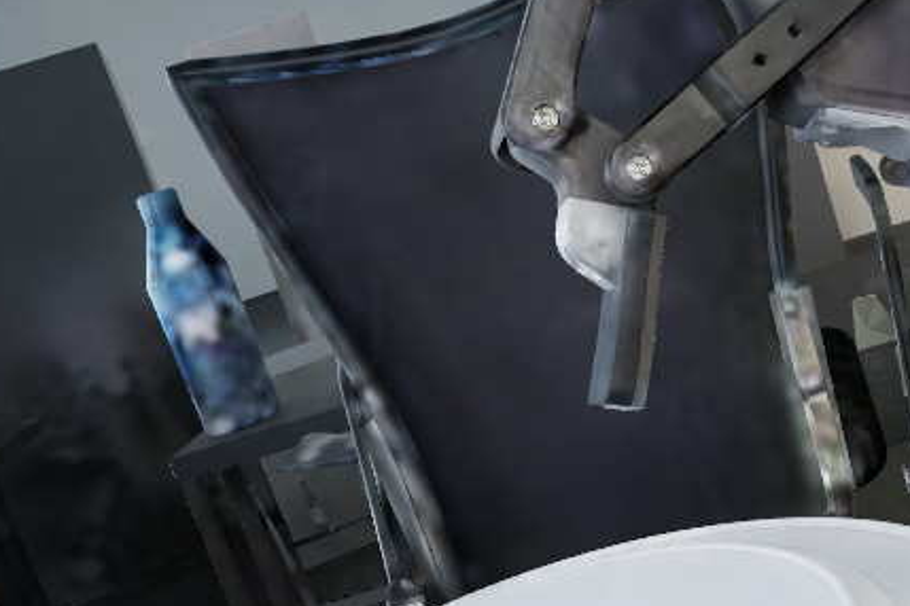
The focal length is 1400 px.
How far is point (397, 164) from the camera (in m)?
1.107
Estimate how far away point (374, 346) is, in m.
1.140
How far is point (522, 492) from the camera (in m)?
1.161
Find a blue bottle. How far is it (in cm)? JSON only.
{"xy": [183, 251], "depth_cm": 209.4}
